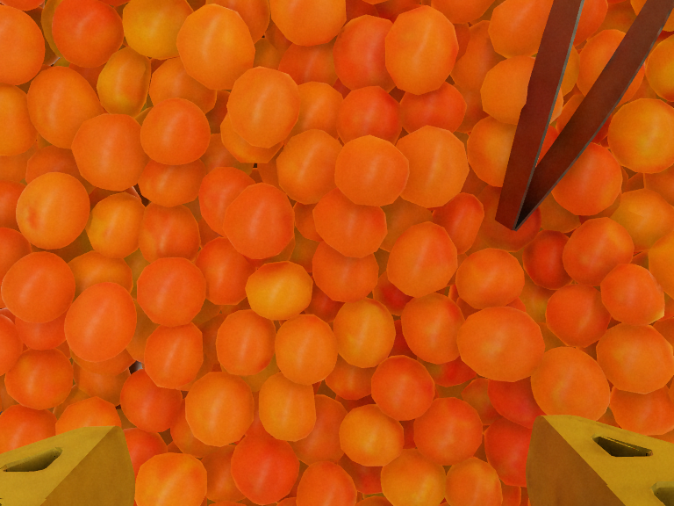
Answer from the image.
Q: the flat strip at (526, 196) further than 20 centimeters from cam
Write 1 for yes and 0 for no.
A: 1
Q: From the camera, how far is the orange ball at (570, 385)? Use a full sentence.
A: From where the picture was taken, the orange ball at (570, 385) is about 24.6 centimeters away.
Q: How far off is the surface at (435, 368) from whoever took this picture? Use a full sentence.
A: The distance between the lens and the surface at (435, 368) is 28.8 centimeters.
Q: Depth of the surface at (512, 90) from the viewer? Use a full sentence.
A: The range from the camera to the surface at (512, 90) is 23.9 centimeters.
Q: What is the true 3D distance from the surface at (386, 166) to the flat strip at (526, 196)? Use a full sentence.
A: Going straight from the surface at (386, 166) to the flat strip at (526, 196) covers 6.7 centimeters.
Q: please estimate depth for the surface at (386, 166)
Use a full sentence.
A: The depth of the surface at (386, 166) is 22.3 centimeters.
